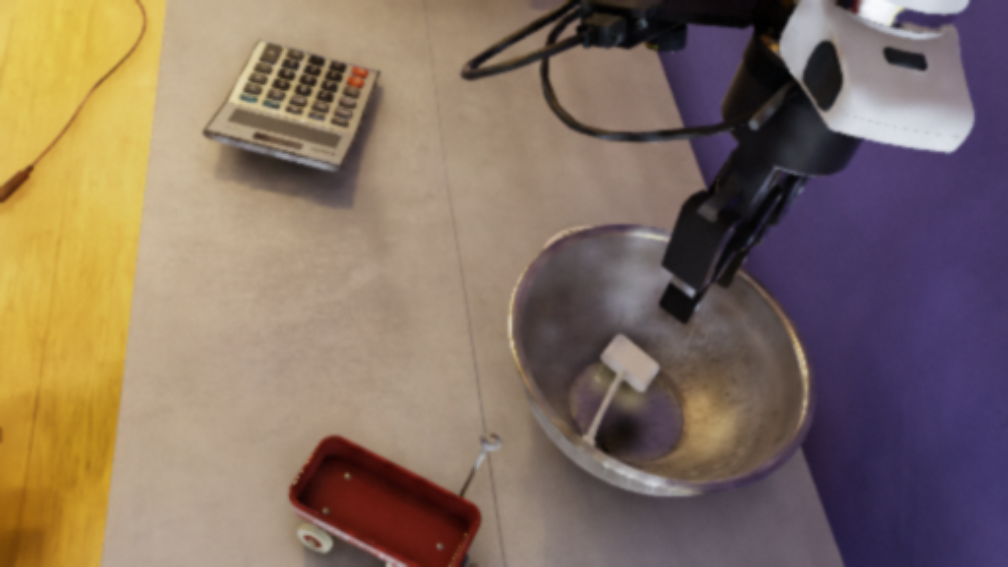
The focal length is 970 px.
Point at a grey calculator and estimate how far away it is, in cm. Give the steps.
Pixel: (282, 101)
Edge pixels: (232, 88), (361, 123)
Apparent size = sqrt((361 - 232)**2 + (123 - 88)**2) = 134 px
True size ~ 10.1 cm
Depth = focal length * true size / apparent size = 970 * 10.1 / 134 = 73.1 cm
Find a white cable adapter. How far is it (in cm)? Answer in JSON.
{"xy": [632, 369], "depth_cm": 65.6}
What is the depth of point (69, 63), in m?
1.795
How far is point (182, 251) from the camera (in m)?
0.654
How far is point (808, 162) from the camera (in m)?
0.491
